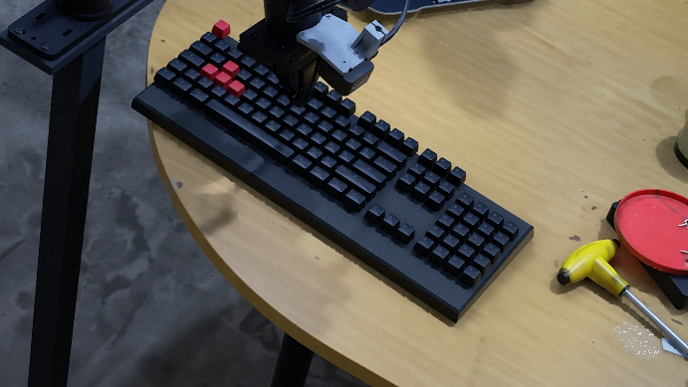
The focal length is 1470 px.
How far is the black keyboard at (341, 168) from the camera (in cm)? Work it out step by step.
True size ≈ 44.0 cm
Edges: (175, 57), (500, 274)
Size in pixels = sqrt((500 - 175)^2 + (274 - 57)^2) = 391 px
Distance from the camera = focal length * true size / size in pixels = 1470 * 44.0 / 391 = 165.4 cm
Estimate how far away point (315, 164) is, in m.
1.596
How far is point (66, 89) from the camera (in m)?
1.791
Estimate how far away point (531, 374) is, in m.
1.473
